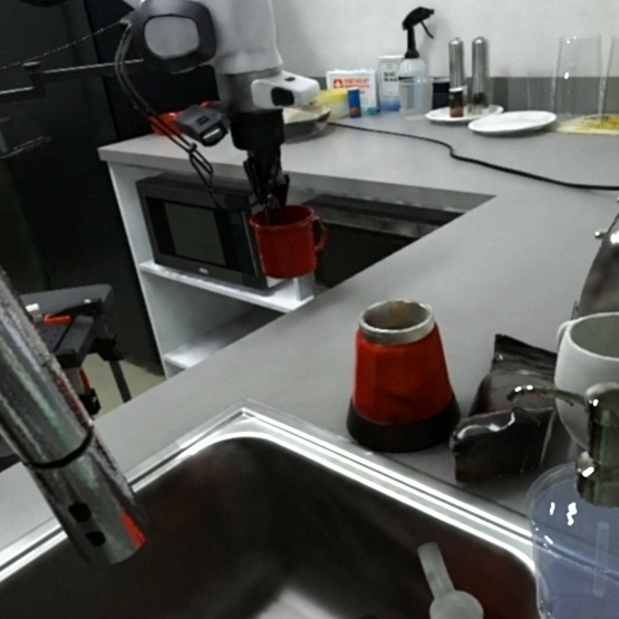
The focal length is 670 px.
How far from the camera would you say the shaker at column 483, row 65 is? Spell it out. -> one thousand nine hundred forty-two millimetres
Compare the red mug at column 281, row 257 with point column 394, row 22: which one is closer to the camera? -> the red mug at column 281, row 257
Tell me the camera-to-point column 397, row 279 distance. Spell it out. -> nine hundred ninety-eight millimetres
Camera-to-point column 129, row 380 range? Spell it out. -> two thousand seven hundred fifty millimetres
